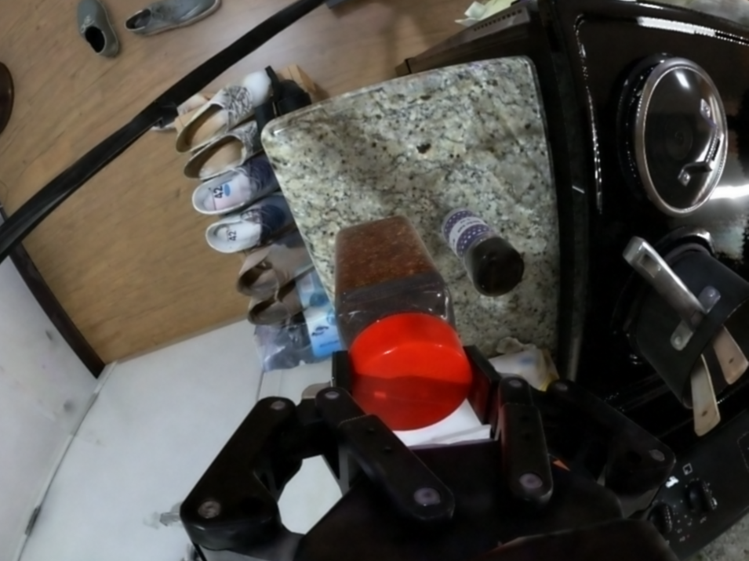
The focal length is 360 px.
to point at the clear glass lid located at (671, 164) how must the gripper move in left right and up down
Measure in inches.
right: 11.6, up: 5.9
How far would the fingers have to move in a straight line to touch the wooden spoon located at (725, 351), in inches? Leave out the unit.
12.4
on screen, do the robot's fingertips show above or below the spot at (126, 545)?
above
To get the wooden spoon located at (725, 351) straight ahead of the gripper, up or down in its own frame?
down
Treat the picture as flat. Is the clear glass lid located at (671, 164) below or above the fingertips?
above
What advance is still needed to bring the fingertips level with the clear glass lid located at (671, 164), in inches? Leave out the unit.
4.0
